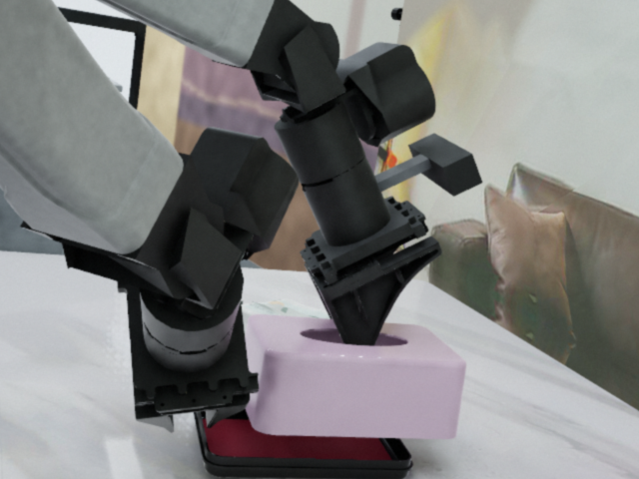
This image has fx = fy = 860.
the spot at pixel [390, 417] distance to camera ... 64.5 cm.
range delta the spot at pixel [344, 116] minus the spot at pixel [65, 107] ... 31.2 cm.
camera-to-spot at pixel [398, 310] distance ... 112.8 cm.
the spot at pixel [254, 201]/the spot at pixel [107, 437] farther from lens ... The spot at pixel [107, 437].
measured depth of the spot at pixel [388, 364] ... 63.7 cm.
